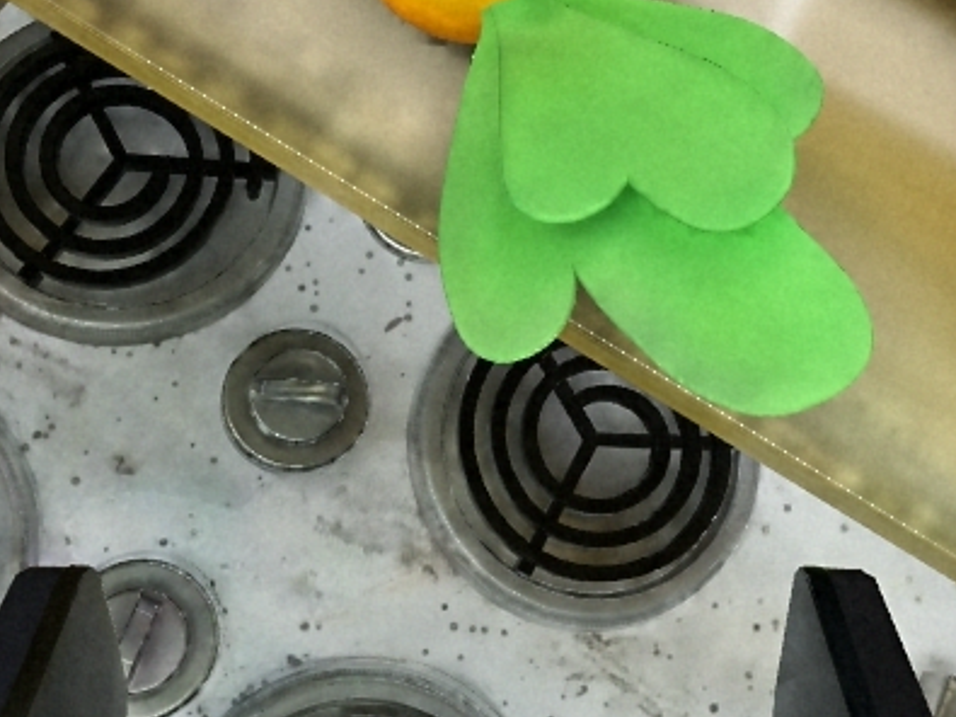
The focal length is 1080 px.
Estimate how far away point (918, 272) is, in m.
0.177
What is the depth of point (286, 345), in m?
0.396
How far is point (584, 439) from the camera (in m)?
0.402
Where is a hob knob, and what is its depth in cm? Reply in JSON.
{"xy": [311, 398], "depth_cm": 37.6}
